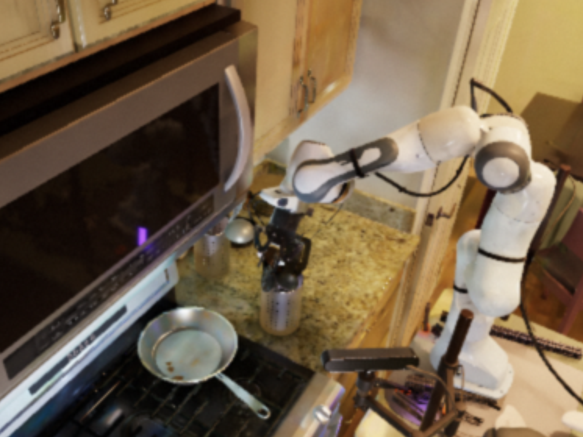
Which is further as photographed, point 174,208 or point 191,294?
point 191,294

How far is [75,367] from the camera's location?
1417 mm

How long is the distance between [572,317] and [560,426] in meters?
1.12

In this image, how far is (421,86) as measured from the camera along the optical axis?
1.89 metres

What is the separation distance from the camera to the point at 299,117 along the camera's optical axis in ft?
5.53

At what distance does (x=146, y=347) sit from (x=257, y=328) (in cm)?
33.4

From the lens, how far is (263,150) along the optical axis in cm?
155.6

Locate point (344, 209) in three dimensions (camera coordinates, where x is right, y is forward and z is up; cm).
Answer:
(19.8, 226.3, 3.2)

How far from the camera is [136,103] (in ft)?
3.04

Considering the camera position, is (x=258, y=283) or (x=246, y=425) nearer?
(x=246, y=425)

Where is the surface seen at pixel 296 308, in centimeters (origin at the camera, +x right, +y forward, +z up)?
(1.3, 169.3, -25.6)

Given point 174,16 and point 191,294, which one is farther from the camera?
point 191,294

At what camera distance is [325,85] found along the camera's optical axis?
1.81m

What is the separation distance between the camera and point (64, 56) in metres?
0.88

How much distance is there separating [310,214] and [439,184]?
764 millimetres

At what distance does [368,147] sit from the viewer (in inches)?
51.91

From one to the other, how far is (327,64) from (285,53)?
291 millimetres
